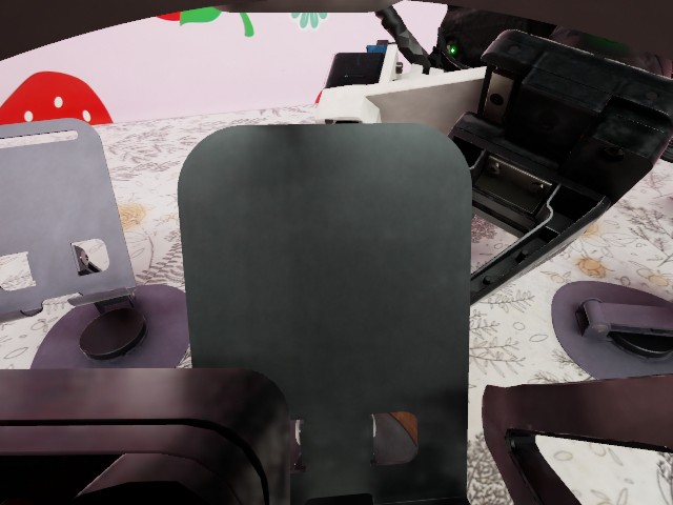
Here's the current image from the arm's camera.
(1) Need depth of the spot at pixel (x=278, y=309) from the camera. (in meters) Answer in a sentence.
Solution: The estimated depth of the spot at pixel (x=278, y=309) from the camera is 0.085 metres.
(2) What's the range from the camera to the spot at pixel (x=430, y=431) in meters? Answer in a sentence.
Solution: The distance between the camera and the spot at pixel (x=430, y=431) comes out to 0.093 metres.
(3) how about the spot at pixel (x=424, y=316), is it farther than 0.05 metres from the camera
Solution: Yes.
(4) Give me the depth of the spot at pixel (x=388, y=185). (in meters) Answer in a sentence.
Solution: Judging by eye, the spot at pixel (x=388, y=185) is 0.084 metres from the camera.
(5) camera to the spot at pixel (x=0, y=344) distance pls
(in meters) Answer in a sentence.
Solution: The spot at pixel (x=0, y=344) appears at a camera distance of 0.205 metres.
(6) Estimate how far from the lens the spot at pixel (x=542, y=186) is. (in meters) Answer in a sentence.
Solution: Measured from the camera, the spot at pixel (x=542, y=186) is 0.140 metres away.
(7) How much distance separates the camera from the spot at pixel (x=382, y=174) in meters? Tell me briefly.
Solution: The spot at pixel (x=382, y=174) sits 0.083 metres from the camera.
